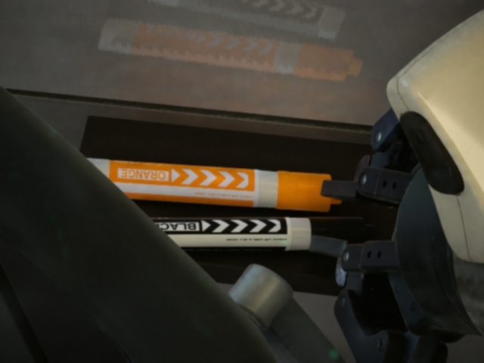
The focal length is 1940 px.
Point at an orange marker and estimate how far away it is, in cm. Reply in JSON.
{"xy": [156, 180], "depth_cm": 88.3}
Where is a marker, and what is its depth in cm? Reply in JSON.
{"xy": [239, 231], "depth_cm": 86.7}
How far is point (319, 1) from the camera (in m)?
0.79
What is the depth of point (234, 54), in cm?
84.4
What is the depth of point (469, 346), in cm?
112.8
